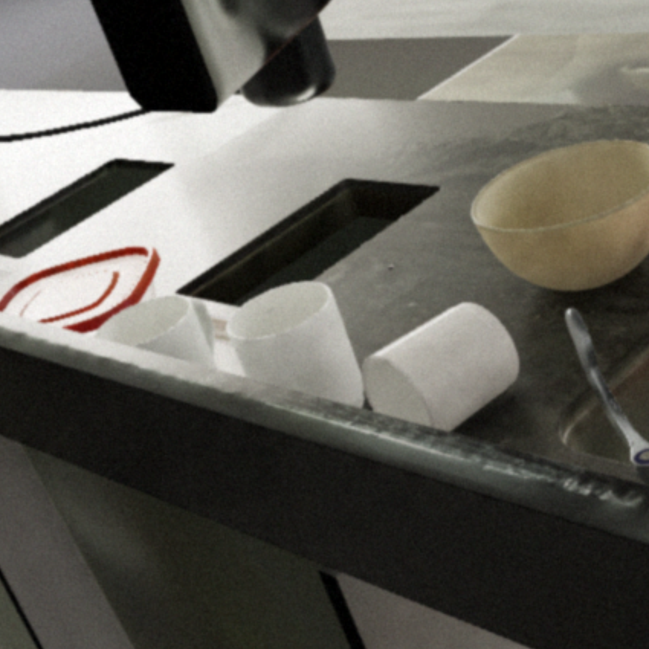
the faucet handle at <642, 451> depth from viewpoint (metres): 0.8
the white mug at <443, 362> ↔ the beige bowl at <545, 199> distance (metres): 0.3
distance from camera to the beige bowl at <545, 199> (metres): 1.2
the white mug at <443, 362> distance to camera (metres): 0.9
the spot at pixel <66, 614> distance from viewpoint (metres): 1.5
